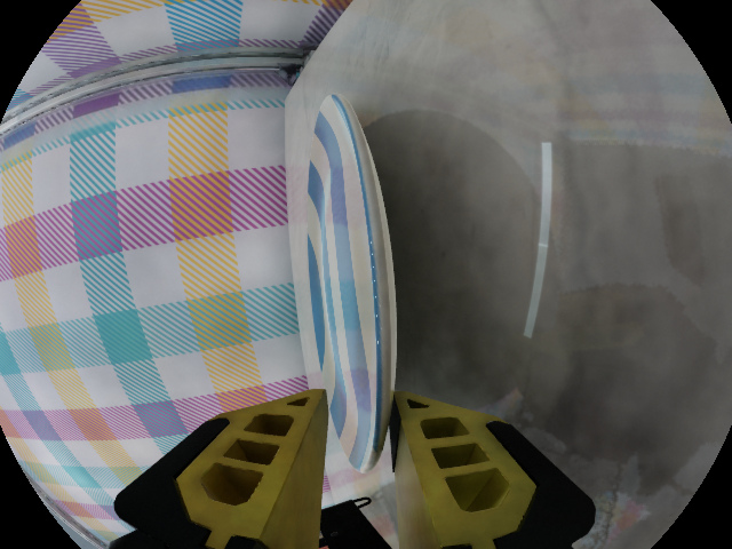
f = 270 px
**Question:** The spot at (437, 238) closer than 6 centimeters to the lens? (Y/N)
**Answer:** N.

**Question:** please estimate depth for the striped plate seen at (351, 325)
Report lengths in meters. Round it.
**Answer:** Maybe 0.12 meters.

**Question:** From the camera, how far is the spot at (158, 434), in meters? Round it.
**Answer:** Around 0.35 meters.

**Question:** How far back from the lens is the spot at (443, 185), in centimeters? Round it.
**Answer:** Around 9 centimeters.

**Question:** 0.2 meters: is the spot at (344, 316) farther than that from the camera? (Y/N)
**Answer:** N.

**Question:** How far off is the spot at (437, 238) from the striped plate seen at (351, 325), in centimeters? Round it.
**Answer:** They're about 5 centimeters apart.

